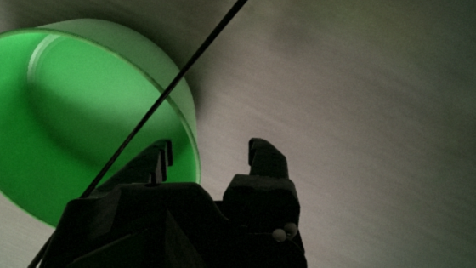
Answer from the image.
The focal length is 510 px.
As shown by the wrist cam, the gripper reaches the spot at [89, 180] in aim by moving down.
To line up with the spot at [4, 78], the gripper must shift left.
The spot at [87, 122] sits eight centimetres from the gripper's fingertips.
In the pointing direction, the distance still to close between the jaws and the spot at [4, 78] is four centimetres.
I need to move sideways to line up with the spot at [89, 180], and the move is six centimetres to the left.
Moving straight along its axis, the tool tip reaches the level of the spot at [89, 180] after four centimetres.
